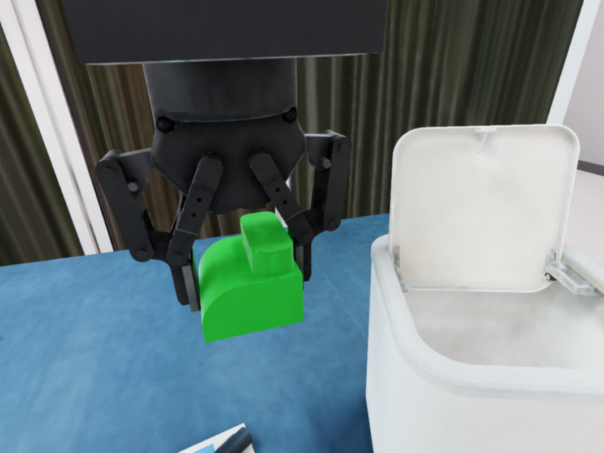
1. Estimate the distance from the camera to the surface at (428,193). (Unit: inches) Format: JSON
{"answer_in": 9.2}
2. depth check: the green block at pixel (258,288) vs the surface at (377,291), which is farther
Format: JSON
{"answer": "surface at (377,291)"}
3. Checking: how far is the surface at (271,142) from my camera right now in inches? Format: JSON
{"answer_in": 6.9}
4. nearer the camera? the surface at (238,436) or the surface at (231,266)
Format: JSON
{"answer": "surface at (231,266)"}
5. I want to know how far the surface at (577,312) is from the camera. (Unit: inches) Format: JSON
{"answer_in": 9.2}
